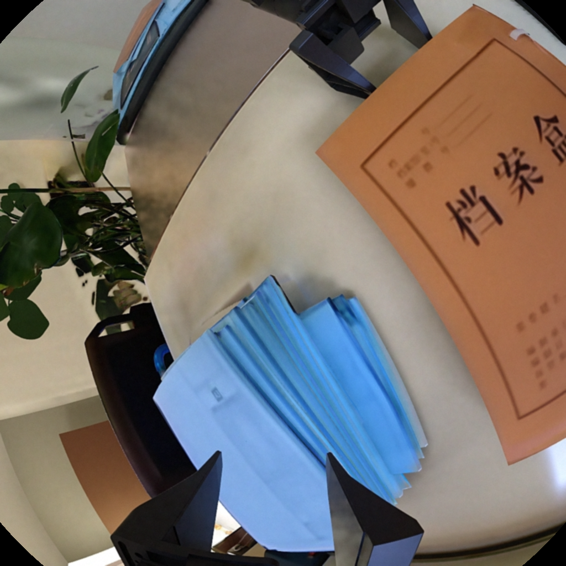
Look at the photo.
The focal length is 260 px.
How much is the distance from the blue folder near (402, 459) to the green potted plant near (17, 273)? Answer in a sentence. That's roughly 80.5 centimeters.
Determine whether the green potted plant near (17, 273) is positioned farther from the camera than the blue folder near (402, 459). yes
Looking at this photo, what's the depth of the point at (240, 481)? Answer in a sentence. It's 23.9 centimeters away.
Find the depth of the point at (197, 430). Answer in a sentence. It's about 25.9 centimeters away.
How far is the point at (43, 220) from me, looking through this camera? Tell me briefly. Depth: 41.5 centimeters.
